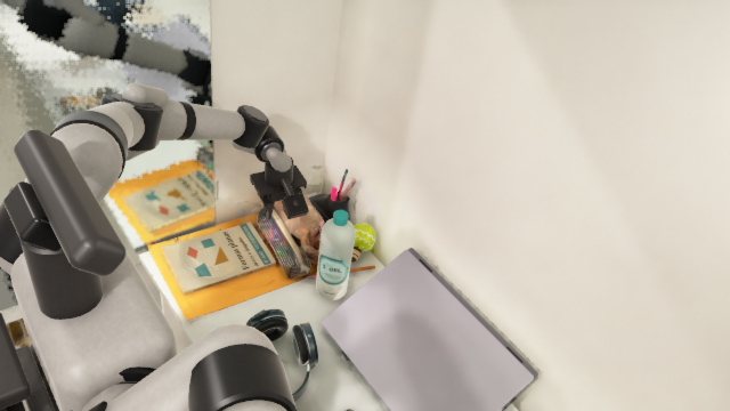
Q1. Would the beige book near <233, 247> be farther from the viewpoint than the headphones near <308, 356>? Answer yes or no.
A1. yes

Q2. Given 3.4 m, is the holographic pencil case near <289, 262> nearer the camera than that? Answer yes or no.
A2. yes

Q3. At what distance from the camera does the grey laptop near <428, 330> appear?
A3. 1.27 m

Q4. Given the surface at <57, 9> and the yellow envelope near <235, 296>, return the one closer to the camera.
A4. the surface at <57, 9>

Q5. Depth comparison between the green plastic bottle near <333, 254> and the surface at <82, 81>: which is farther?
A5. the green plastic bottle near <333, 254>

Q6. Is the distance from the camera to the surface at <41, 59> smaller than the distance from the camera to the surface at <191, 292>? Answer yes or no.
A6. yes

